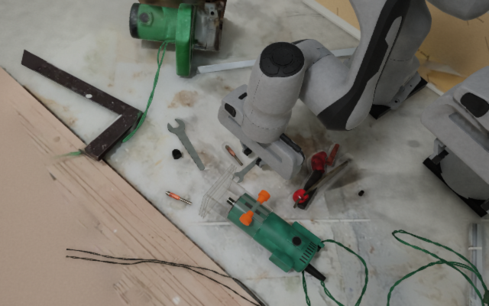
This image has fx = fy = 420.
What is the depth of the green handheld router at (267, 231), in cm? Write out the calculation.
Real span ≈ 26.9 cm
Edges: (211, 186), (325, 278)
Apparent span = sqrt((325 - 211)^2 + (278 - 186)^2) = 146 px
Depth = focal length * real span / apparent span = 420 * 26.9 / 146 = 77.4 cm
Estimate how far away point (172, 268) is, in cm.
75.1
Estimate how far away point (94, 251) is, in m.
0.749
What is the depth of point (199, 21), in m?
0.963
